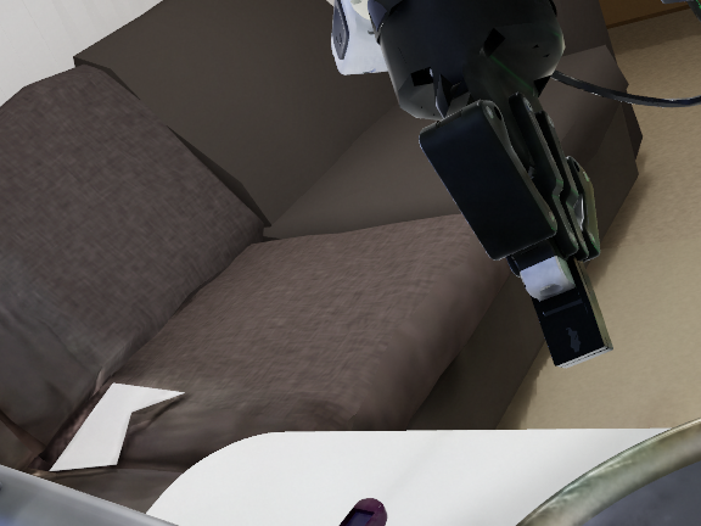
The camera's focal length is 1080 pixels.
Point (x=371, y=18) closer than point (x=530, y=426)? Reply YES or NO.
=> YES
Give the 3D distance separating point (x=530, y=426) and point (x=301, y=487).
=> 1260 mm
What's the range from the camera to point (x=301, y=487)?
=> 804 mm
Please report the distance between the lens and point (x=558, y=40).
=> 446 mm
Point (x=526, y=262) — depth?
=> 417 mm
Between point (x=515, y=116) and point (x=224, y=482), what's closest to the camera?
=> Point (x=515, y=116)
